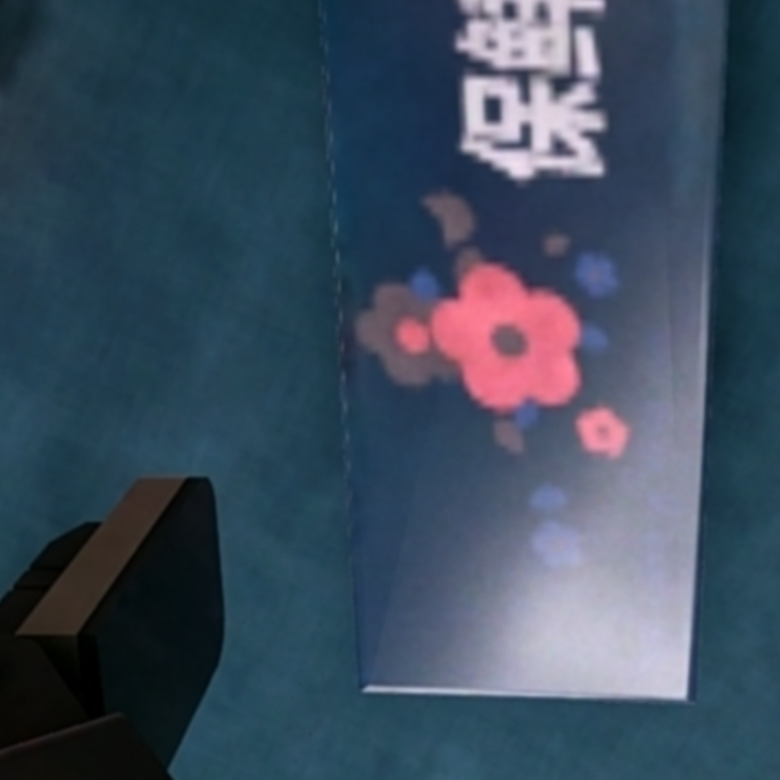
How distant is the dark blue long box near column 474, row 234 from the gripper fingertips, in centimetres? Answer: 5.5 cm
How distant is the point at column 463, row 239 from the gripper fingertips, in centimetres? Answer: 5.5 cm
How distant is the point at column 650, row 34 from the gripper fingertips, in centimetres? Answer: 7.0 cm
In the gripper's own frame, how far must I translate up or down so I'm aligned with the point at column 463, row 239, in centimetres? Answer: up: 2.4 cm
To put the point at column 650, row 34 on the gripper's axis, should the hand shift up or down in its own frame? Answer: up
